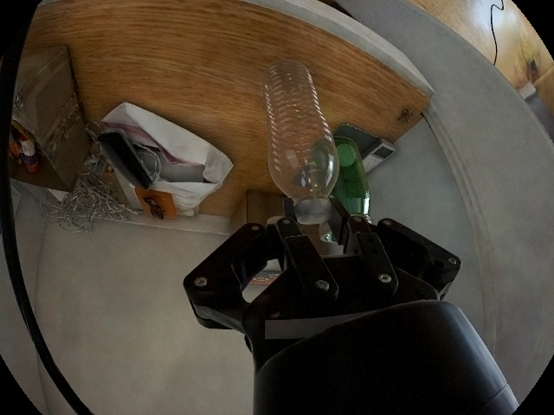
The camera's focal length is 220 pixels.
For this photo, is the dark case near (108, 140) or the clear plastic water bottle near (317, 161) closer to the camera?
The clear plastic water bottle
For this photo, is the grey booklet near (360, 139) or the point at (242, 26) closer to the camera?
The point at (242, 26)
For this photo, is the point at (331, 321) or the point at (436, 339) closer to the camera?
The point at (436, 339)
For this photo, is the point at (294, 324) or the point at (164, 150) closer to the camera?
The point at (294, 324)
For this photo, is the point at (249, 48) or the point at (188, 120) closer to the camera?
The point at (249, 48)
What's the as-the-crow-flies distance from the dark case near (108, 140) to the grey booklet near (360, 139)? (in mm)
438 millimetres
